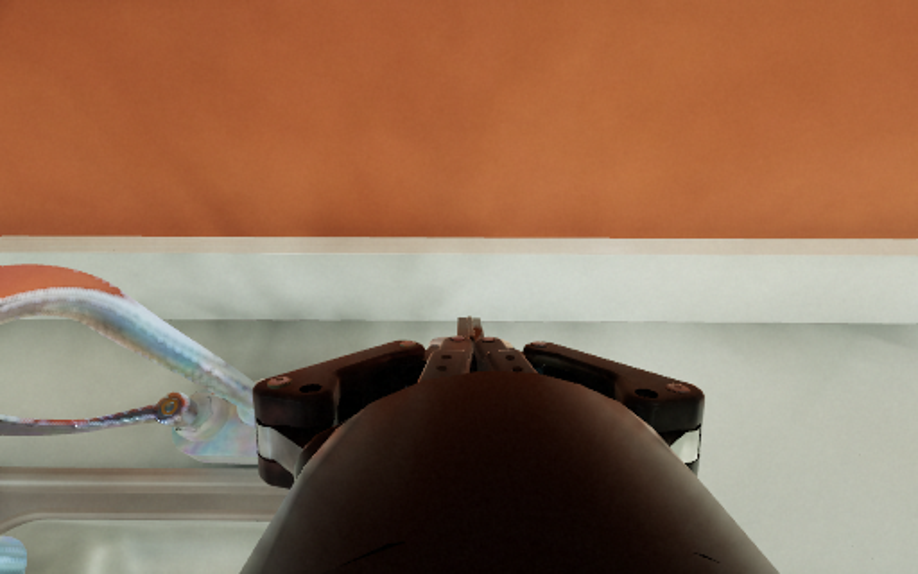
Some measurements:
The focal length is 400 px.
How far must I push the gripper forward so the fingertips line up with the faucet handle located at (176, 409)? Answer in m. 0.049 m
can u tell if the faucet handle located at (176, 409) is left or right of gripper left
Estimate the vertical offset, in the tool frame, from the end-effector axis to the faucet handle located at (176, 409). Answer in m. down by 0.065 m
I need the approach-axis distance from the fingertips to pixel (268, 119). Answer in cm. 2.7 cm
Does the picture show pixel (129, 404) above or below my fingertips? below
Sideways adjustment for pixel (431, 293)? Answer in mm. left by 27 mm
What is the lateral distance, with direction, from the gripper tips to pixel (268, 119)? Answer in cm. left by 10.1 cm
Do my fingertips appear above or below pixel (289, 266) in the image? below
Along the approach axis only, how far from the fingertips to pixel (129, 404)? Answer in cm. 11.2 cm
